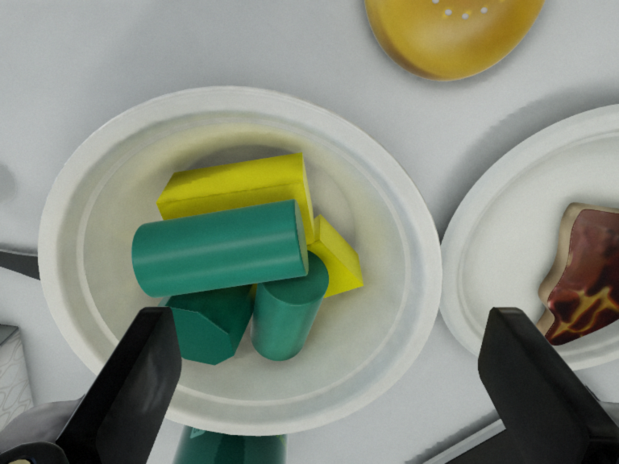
Can you tell how far the green cylinder seen at [238, 250] is from the camera? Use mm.
135
Please report the distance between the lens and point [500, 389]. Use mm.
90
Now find how far the green cylinder seen at [238, 250] is from point [218, 60]. Use mm.
90
In this image, is point [17, 286] over 400 mm away from the camera?
Nope.
Please determine whether point [218, 60] is closer to the camera than point [500, 359].
Nope.
camera to point [371, 268] distance pls
Use mm.
190
please estimate depth for point [357, 408]
Use mm.
176
If you stretched a string from point [500, 359] straight to point [500, 389], how long would it be? Use mm.
7
